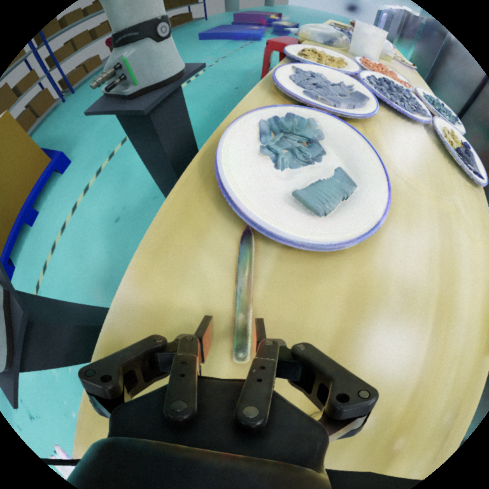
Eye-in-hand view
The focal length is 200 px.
Prompt: Does the metal blade strip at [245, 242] lie closer than 10 cm to the tips of the claw? (yes/no)
Response: yes

Prompt: Does pixel [246, 252] lie closer than 3.3 cm to the tips of the claw? (yes/no)
Response: no

Prompt: Does pixel [342, 195] lie closer than 7 cm to the tips of the claw? (yes/no)
Response: no

Prompt: Does pixel [325, 162] lie closer than 9 cm to the tips of the claw? (yes/no)
Response: no

